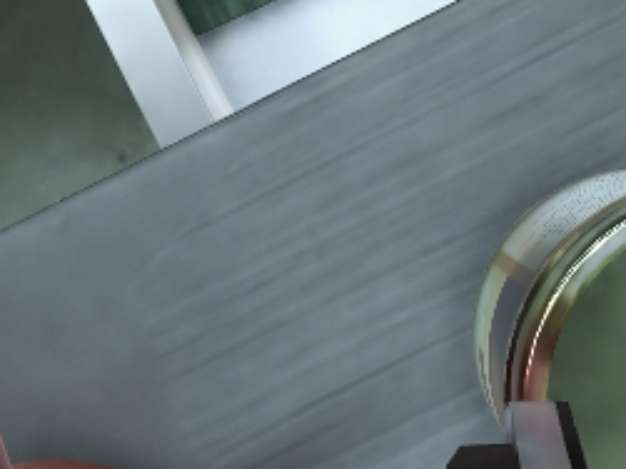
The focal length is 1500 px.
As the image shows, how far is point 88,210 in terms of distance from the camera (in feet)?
1.11

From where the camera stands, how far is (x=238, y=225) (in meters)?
0.34

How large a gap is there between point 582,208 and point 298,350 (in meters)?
0.09

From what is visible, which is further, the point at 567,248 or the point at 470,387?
the point at 470,387

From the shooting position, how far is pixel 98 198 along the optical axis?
338 mm

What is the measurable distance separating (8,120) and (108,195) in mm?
951

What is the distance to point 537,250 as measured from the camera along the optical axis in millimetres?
280

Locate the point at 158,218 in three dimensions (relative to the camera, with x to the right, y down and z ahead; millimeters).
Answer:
(-35, -4, 338)

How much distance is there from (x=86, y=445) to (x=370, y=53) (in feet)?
0.36

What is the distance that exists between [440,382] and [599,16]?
89 mm

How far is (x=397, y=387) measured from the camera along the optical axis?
0.34 metres

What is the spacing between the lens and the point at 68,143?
126.2cm

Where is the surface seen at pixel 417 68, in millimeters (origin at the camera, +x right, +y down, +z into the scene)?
(23, -37, 335)

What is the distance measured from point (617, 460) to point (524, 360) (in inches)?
0.90

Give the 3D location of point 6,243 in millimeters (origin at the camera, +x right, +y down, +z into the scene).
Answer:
(-69, 2, 339)

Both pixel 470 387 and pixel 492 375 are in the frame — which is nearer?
pixel 492 375

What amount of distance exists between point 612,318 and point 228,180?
0.12 m

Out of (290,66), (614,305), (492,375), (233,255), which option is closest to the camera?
(614,305)

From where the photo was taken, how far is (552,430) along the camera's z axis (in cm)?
15.2

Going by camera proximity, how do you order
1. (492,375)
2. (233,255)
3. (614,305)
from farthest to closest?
(233,255) > (492,375) > (614,305)

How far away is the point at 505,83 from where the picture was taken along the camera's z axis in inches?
13.20

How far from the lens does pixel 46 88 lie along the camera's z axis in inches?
49.58
